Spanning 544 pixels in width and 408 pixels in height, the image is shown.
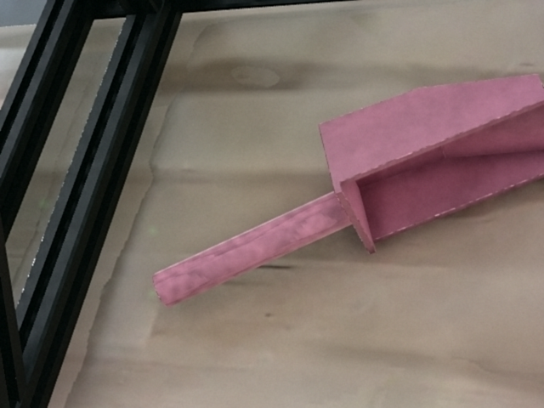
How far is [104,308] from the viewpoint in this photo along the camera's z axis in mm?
439

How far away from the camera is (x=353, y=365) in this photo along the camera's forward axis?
1.255 ft

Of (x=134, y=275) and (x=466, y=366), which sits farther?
(x=134, y=275)

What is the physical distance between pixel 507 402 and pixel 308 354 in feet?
0.26

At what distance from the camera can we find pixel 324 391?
0.38m

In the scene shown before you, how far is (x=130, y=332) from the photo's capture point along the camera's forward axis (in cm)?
42.7

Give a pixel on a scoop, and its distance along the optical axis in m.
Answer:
(377,169), 0.368 m

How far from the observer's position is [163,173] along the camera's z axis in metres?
0.47

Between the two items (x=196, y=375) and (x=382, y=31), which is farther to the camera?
(x=382, y=31)

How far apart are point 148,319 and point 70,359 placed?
0.04m

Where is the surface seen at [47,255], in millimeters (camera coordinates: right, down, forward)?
(-99, 23, 439)

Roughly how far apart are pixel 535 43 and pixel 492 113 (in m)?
0.09

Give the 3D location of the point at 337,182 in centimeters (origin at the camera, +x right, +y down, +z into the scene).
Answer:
(2.4, -0.8, 36.9)

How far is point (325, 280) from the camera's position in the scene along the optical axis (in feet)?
1.33

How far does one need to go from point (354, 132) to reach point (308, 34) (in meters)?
0.12

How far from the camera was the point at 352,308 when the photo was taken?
39.6 centimetres

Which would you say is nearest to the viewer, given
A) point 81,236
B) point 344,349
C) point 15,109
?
point 344,349

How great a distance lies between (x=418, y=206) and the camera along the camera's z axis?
0.41 meters
